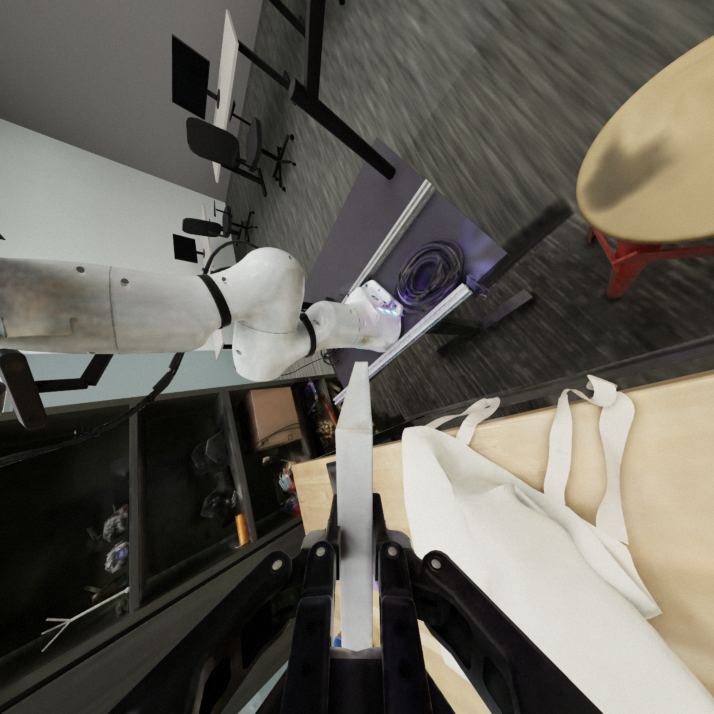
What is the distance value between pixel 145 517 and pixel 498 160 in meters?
2.552

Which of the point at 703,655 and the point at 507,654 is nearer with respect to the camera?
the point at 507,654

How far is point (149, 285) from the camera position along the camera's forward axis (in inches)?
10.40

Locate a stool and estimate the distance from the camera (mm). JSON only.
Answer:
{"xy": [629, 194], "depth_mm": 443}

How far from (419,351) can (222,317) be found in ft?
4.770

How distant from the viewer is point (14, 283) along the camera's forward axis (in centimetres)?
19.2

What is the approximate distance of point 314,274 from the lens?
0.913 meters

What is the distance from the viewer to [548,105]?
102.6 cm

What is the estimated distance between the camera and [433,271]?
529 millimetres

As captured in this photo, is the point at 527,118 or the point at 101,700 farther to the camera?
the point at 527,118

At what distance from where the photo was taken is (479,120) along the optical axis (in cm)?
124.2

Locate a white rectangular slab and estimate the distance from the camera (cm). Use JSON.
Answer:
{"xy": [352, 585], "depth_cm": 12.1}

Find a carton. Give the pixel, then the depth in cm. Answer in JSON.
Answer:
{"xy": [257, 404], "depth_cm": 126.0}

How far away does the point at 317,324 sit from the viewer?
1.500ft

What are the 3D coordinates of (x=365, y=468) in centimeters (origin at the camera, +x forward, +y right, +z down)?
(11.1, 0.4, 5.8)

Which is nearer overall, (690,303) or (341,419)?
(341,419)

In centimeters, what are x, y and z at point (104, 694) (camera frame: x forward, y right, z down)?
(63.2, -74.2, 99.2)

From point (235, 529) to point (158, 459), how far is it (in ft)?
1.990

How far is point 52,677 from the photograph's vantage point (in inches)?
24.09

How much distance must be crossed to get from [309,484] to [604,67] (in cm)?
208.8
